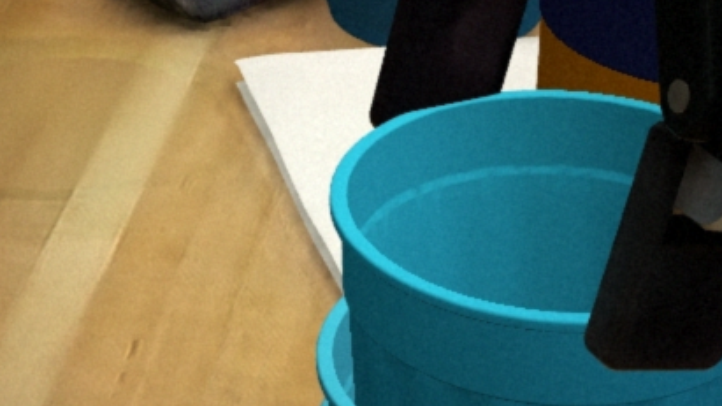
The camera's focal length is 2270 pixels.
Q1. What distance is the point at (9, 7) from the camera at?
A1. 1029mm

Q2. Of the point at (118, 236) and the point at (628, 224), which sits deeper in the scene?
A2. The point at (118, 236)

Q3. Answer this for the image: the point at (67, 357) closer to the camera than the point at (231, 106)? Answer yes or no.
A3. Yes

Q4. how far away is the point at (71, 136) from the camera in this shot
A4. 920mm

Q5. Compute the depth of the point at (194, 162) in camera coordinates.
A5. 901mm

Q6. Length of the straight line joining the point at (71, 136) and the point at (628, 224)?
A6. 616mm

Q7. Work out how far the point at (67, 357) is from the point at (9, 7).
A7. 294mm

